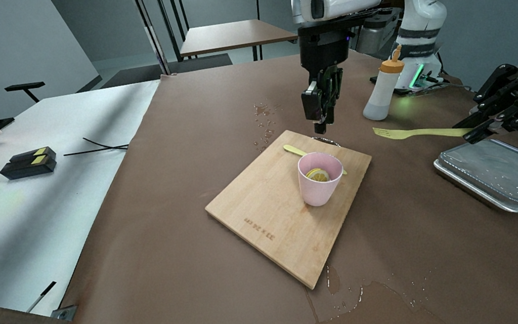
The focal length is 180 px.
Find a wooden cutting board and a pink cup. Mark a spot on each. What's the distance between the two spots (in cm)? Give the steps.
Wooden cutting board: pixel (287, 229), depth ≈ 33.0 cm
Pink cup: pixel (315, 194), depth ≈ 32.4 cm
Difference across the image ≈ 8.0 cm
Depth difference = 33.0 - 32.4 = 0.6 cm
Total distance = √(difference across the image² + depth difference²) = √(8.0² + 0.6²) = 8.0 cm
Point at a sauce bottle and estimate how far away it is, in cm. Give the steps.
Location: (383, 100)
Opposite edges: (373, 119), (388, 73)
Span in the image = √((388 - 373)² + (119 - 73)²) = 48 px
Actual span ≈ 13.5 cm
Distance from the camera = focal length × actual span / span in the image = 180 × 13.5 / 48 = 50.6 cm
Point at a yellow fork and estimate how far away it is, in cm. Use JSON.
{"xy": [406, 134], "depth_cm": 31.3}
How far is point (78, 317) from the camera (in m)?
0.266
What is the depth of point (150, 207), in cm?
41.4
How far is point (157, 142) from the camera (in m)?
0.608
